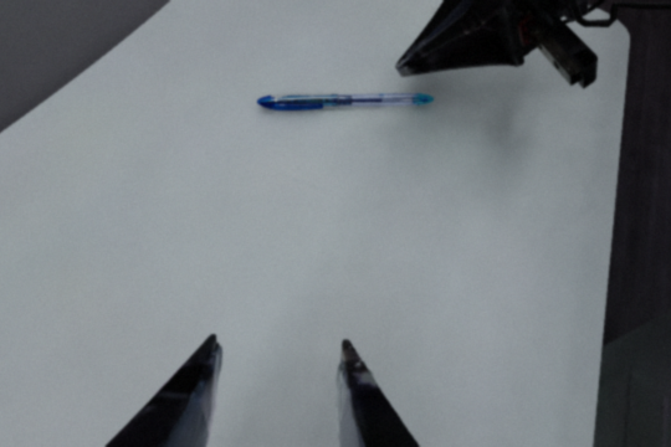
(1) Which one are the fingertips closer to: the blue pen seen at (358, 99) or the point at (92, 98)?
Solution: The blue pen seen at (358, 99)
(2) how far do the fingers have to go forward to get to the point at (500, 237)
Solution: Roughly 16.2cm
(3) how much left or right till im lined up with the point at (500, 237)
Solution: Right 13.8cm
